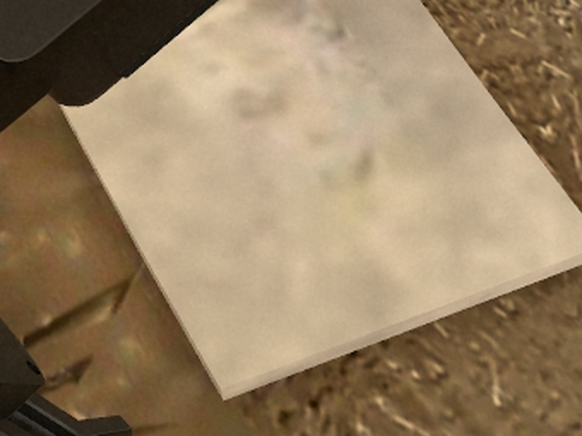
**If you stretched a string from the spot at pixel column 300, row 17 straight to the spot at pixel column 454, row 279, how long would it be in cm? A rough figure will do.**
They're about 14 centimeters apart.

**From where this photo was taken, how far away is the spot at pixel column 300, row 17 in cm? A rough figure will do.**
Estimated at 39 centimeters.

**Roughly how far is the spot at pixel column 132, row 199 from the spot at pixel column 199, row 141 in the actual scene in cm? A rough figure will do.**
That's roughly 4 centimeters.

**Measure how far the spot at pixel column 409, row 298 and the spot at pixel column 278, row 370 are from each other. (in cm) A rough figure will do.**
Close to 6 centimeters.

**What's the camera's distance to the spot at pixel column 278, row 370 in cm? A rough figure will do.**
The camera is 34 centimeters from the spot at pixel column 278, row 370.

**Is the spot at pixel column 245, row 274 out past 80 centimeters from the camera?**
no

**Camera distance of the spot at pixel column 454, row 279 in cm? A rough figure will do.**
Roughly 35 centimeters.

